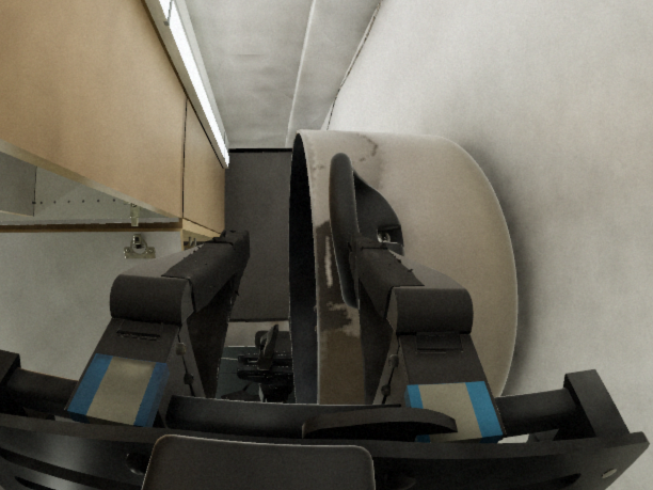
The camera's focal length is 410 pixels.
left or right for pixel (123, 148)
left
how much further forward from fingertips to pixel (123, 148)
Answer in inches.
9.7
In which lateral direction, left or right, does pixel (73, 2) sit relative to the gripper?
left
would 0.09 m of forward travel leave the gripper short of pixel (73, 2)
yes
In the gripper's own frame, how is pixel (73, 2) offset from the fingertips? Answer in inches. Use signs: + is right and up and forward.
[-7.2, 4.5, 6.2]
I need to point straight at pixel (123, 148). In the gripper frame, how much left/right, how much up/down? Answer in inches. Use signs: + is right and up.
[-7.9, -1.6]
